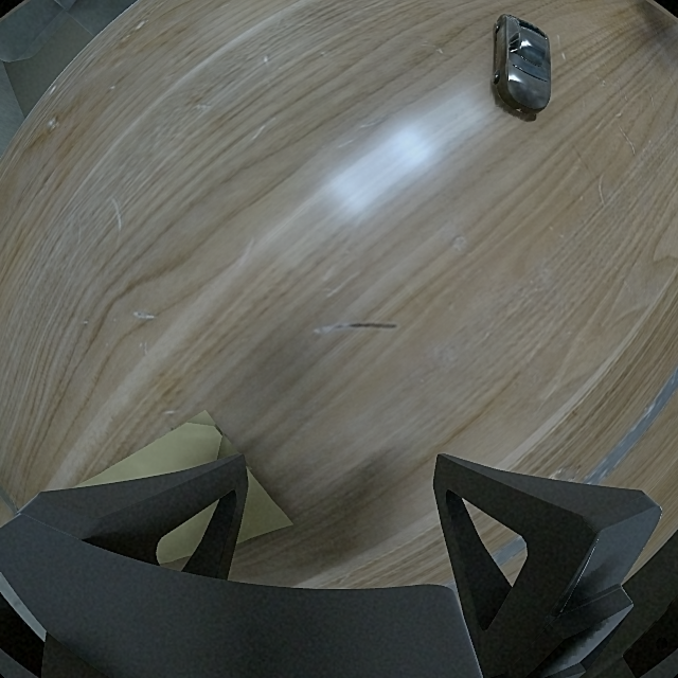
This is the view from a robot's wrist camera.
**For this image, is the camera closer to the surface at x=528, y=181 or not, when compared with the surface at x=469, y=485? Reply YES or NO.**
NO.

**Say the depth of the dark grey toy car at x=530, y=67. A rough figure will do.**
11 centimetres.

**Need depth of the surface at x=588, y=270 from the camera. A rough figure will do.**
14 centimetres, roughly.

